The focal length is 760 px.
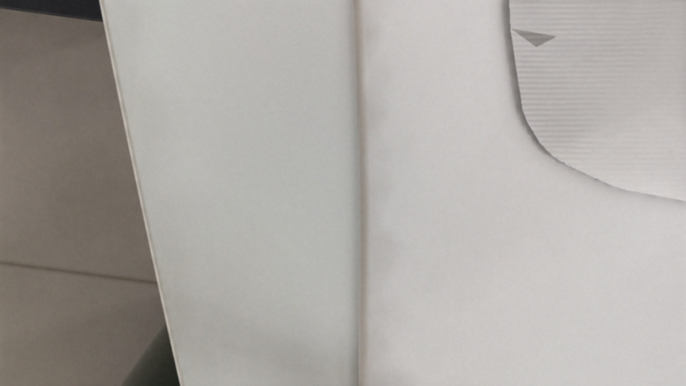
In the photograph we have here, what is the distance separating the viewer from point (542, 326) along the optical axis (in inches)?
4.39

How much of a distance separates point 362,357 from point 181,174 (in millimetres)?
39

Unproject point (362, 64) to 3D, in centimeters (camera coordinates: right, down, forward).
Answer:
(0.3, -1.8, 10.4)

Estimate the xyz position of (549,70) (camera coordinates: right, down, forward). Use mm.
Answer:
(27, -16, 99)

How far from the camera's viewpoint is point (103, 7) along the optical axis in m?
0.11

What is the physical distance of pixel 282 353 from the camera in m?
0.12

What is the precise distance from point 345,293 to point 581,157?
0.04 metres

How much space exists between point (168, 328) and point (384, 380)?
3.5cm

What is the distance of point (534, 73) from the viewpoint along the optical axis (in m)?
0.10

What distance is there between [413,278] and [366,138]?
2.2cm

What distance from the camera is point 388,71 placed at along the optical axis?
0.10 metres

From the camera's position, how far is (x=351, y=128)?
4.24 inches

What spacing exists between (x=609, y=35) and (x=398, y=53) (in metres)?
0.03

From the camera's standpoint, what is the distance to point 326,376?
119 mm

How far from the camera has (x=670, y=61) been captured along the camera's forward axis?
97mm

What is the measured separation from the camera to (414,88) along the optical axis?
0.10 m

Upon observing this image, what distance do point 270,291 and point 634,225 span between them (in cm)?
5.4

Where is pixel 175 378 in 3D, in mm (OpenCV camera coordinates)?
(-148, 164, 668)
